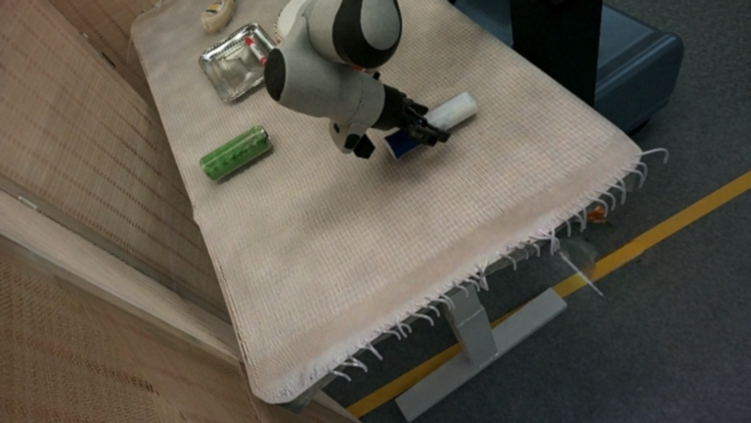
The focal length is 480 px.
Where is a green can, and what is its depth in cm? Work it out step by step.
Pixel: (231, 156)
Edges: (203, 172), (267, 134)
Apparent size = √((267 − 203)² + (172 − 134)²) = 74 px
Real size ≈ 15.0 cm
Depth = focal length × real size ÷ apparent size = 480 × 15.0 ÷ 74 = 97.3 cm
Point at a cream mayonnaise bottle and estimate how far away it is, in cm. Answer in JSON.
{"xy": [209, 17], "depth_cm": 132.6}
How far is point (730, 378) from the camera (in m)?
1.19
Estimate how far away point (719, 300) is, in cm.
129.2
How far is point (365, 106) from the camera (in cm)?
74.3
